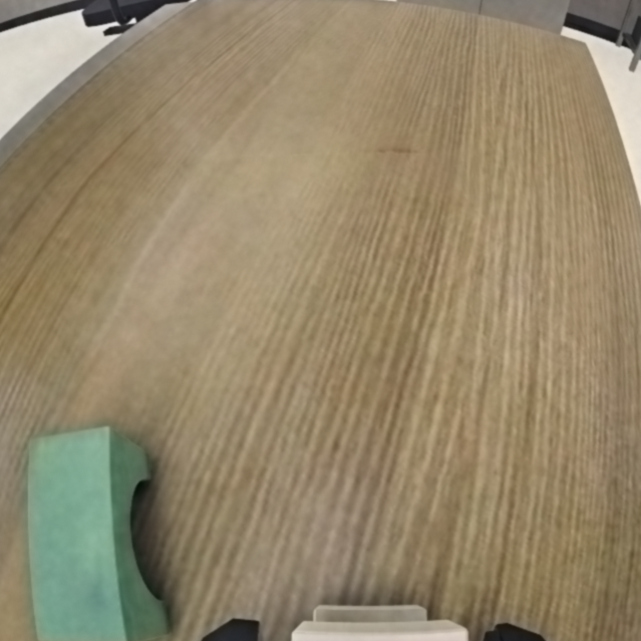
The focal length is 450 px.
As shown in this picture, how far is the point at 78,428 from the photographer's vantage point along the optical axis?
148 millimetres

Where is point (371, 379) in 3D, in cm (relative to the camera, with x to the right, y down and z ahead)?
(1.7, 2.0, 15.2)

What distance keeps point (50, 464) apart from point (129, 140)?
0.667ft

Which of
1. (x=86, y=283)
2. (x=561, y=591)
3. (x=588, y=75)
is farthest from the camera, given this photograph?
(x=588, y=75)

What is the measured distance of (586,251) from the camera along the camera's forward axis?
178mm

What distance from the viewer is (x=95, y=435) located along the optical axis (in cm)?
11.5

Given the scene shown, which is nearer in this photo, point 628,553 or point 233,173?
point 628,553

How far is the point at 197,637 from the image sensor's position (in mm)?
109

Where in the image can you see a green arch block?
(81, 537)

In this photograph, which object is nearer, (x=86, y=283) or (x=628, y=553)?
(x=628, y=553)

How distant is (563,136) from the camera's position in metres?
0.23

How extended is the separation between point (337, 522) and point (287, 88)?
9.78 inches

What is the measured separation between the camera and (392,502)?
0.13 metres

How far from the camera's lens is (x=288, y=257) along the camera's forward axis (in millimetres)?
183

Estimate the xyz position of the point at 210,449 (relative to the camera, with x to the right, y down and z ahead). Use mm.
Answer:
(-37, 42, 142)

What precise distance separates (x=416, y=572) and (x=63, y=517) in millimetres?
104

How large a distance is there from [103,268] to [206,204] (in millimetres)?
56

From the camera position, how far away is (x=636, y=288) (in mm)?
166
